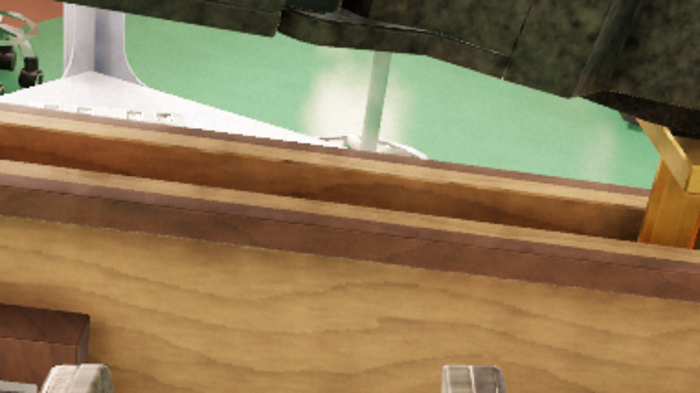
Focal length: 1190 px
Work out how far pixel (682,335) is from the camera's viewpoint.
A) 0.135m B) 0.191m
B
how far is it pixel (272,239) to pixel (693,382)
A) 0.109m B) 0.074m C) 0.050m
B
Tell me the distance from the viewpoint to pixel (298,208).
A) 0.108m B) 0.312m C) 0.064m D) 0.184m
D
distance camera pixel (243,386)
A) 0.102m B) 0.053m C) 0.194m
C
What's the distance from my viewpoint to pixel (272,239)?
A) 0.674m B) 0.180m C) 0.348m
B
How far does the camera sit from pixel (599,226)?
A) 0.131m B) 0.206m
B
